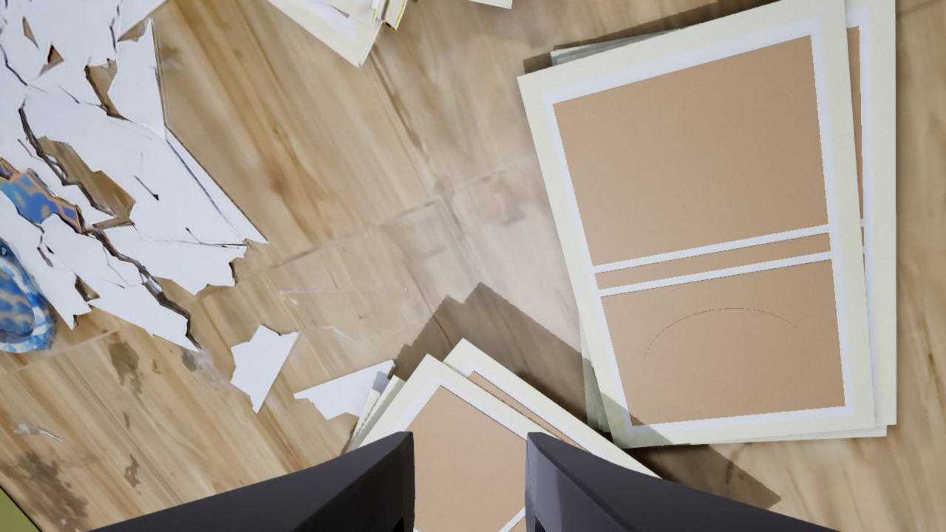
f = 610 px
Can you confirm the rectangular tan panel at 729,362 lies to the right of the end effector? Return a boolean.
=> True
Quick one: gripper-relative move to point 681,42, all three components? (Unit: inches)
=> Right 4.2 inches, up 3.8 inches, forward 9.5 inches
does the gripper need to shift left to line up with the card scrap at 195,258
Return a boolean.
=> True
Where do I need to move, side to side and up and down, to be pointing at point 670,166? (Unit: inches)
=> Right 4.3 inches, up 1.3 inches
Give the distance from the end effector fingertips to the white card scrap at 267,349. (Unit: inches)
=> 16.2 inches
does point 736,414 fall within 7.9 inches of gripper tips
Return a boolean.
=> False
What's the forward offset of the card scrap at 195,258 from the fingertips along the tool axis? (Unit: inches)
=> 13.9 inches
Along the approach axis, how far is the rectangular tan panel at 729,362 ahead of the jaws? (Unit: inches)
=> 10.6 inches
